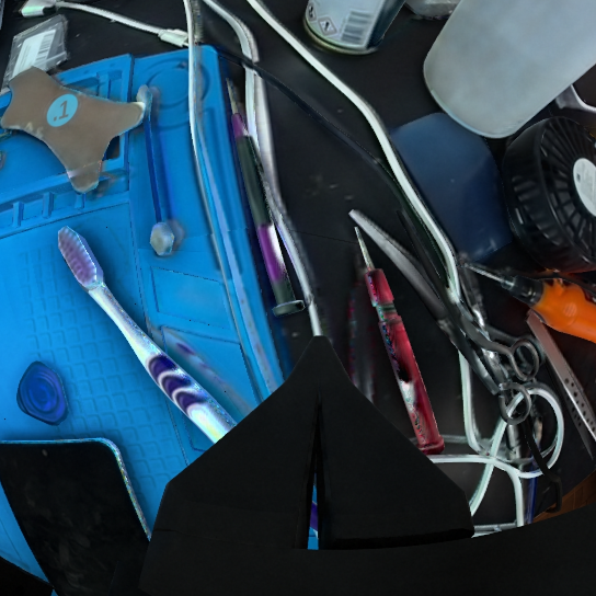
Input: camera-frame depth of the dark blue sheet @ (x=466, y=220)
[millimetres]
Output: The distance between the lens and the dark blue sheet @ (x=466, y=220) is 165 mm.
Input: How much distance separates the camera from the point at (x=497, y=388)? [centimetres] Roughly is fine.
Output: The point at (x=497, y=388) appears at a camera distance of 15 cm.
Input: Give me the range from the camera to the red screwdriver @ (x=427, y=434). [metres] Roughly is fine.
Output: The estimated depth of the red screwdriver @ (x=427, y=434) from the camera is 0.15 m.
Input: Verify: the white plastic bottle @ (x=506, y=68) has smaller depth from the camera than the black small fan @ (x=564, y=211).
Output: yes
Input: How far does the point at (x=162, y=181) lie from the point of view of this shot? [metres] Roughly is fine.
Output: The camera sees the point at (x=162, y=181) at a depth of 0.14 m.
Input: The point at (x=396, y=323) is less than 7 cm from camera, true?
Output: no
